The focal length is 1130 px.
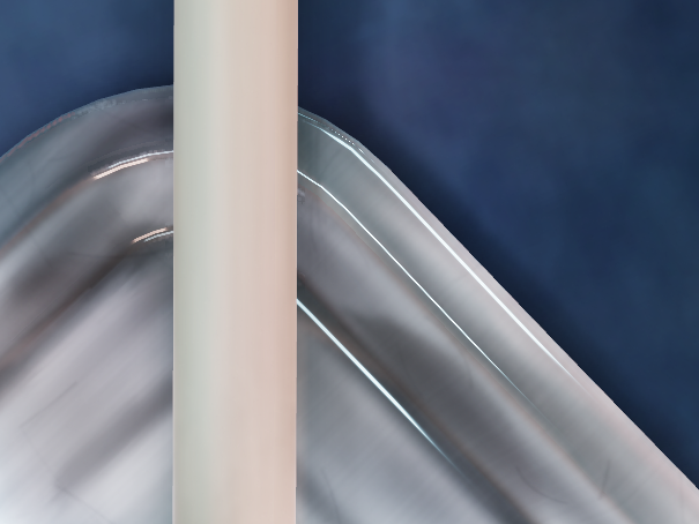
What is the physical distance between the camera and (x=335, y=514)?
0.173 meters

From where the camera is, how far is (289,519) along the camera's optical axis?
0.492ft

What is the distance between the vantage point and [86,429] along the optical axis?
0.566 ft

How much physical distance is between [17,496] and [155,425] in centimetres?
2.3

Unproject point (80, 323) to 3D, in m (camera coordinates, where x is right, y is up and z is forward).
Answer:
(-0.042, -0.010, 0.174)

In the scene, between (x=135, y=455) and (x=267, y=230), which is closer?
(x=267, y=230)

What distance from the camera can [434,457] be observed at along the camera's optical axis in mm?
174

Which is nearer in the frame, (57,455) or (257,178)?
(257,178)

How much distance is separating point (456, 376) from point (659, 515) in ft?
0.110

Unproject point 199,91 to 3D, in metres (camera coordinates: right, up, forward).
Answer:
(-0.019, 0.022, 0.144)

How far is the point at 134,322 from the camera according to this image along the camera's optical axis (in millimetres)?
174

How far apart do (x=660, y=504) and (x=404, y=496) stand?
0.125 ft

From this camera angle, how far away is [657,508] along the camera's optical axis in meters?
0.157

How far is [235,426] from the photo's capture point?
0.145m

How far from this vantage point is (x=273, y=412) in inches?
5.77

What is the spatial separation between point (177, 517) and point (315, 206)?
4.7cm
